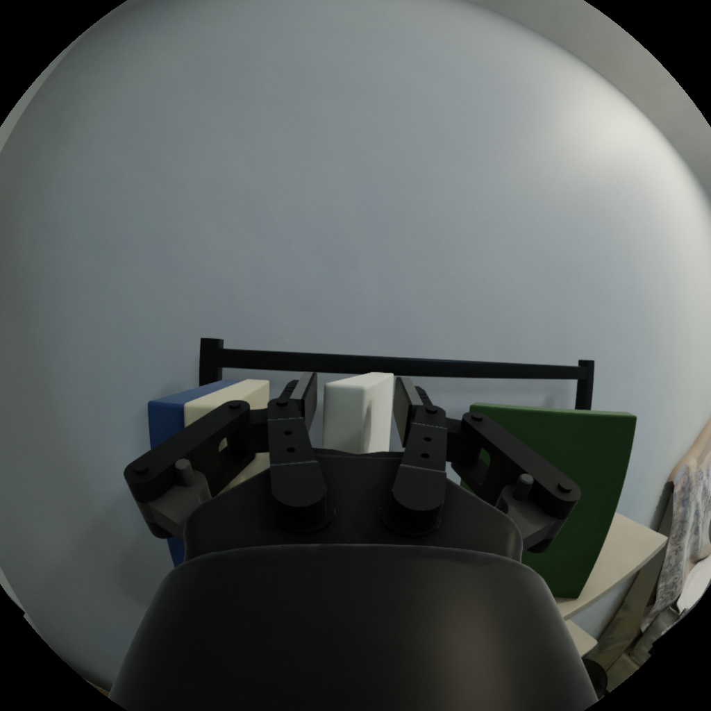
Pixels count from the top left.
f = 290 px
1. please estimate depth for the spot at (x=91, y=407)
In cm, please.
30 cm
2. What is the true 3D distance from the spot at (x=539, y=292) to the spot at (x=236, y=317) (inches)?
17 in
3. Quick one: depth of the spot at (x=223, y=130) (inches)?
13 in
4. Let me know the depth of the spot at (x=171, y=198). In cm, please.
31 cm
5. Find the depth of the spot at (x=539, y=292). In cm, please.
38 cm
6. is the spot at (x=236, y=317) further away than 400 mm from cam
no
